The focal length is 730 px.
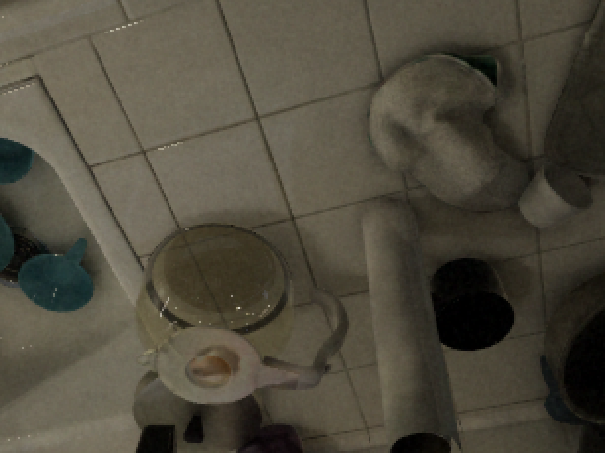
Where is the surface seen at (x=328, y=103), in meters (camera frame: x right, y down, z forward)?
(0.020, -0.105, 0.651)

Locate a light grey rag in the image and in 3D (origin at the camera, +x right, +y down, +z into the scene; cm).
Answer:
[450, 89], at (11.8, -10.9, 62.2)

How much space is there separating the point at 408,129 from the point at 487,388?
0.377m

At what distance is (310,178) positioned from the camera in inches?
27.31

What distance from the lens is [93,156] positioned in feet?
2.210

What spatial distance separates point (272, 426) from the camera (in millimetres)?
895

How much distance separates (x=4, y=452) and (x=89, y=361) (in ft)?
0.544

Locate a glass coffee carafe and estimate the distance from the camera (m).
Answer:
(223, 282), 0.631 m

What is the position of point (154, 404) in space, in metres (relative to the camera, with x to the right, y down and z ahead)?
(-0.178, 0.214, 0.842)

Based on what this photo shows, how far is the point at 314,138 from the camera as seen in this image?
0.670 meters

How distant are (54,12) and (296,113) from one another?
218 mm

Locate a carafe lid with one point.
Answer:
(213,371)

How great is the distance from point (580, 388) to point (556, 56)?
36.1 centimetres

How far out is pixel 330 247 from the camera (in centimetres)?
74.1

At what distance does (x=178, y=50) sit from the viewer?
619 mm

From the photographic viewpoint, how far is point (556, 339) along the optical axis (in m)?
0.737

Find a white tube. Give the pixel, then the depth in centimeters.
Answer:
(418,412), 49.3 centimeters

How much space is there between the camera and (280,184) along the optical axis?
2.287 ft
